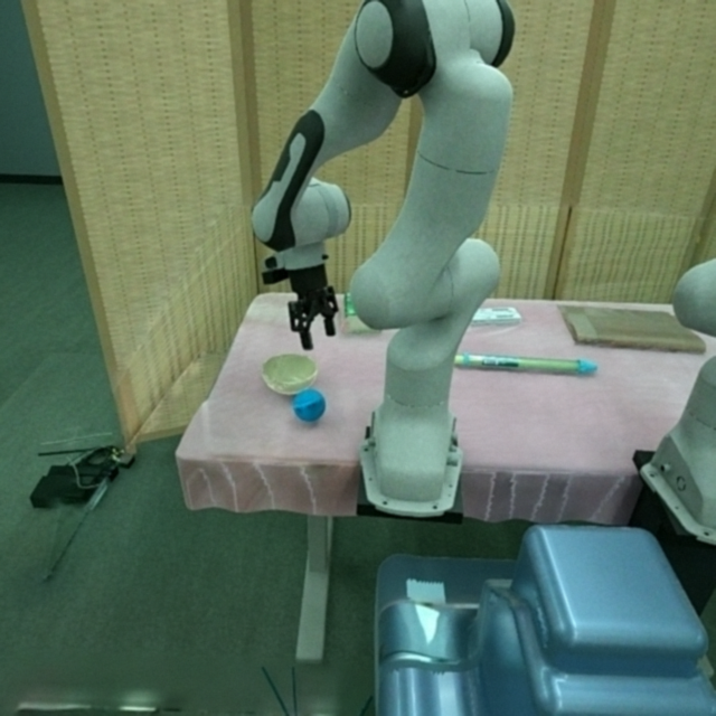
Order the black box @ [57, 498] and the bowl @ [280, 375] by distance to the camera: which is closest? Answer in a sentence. That's the bowl.
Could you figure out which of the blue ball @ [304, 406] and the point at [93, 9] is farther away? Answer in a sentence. The point at [93, 9] is farther.
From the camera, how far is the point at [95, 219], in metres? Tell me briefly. Roughly 1.71 metres from the viewpoint.
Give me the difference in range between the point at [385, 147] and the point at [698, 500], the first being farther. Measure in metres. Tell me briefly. Roughly 0.82 metres.
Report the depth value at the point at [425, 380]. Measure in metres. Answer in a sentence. The point at [425, 380] sits about 0.90 metres away.
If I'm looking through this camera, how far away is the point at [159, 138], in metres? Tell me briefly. Close to 1.66 metres.
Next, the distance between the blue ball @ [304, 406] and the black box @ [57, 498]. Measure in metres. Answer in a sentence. I get 1.23 metres.
